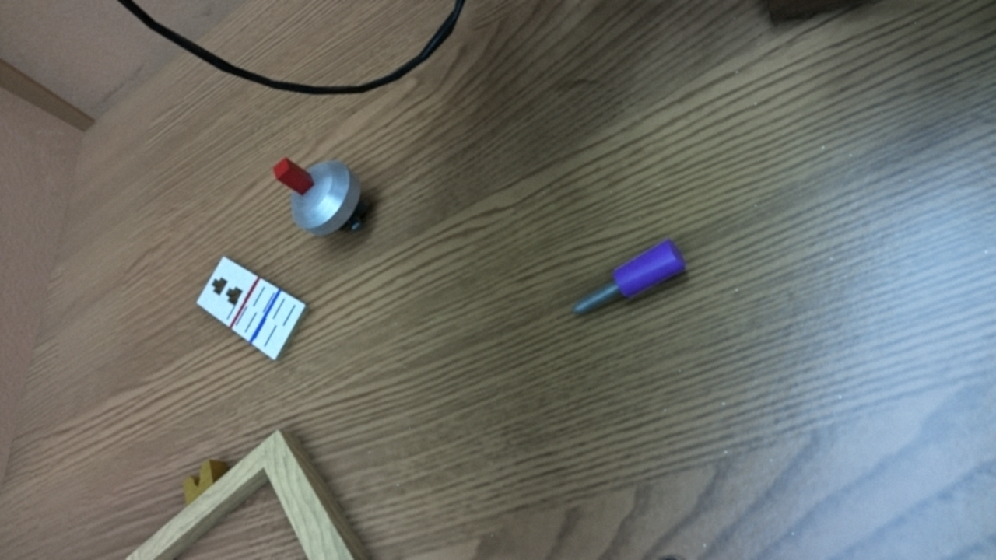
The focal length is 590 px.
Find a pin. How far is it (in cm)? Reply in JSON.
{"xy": [636, 278], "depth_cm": 24.0}
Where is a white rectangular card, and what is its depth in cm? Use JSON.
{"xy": [258, 303], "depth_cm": 37.2}
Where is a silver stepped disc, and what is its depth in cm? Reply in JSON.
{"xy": [324, 214], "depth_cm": 32.8}
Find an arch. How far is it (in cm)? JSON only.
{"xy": [297, 490], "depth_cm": 28.9}
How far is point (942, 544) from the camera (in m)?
0.17
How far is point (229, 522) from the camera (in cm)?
32.2
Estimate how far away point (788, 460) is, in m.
0.20
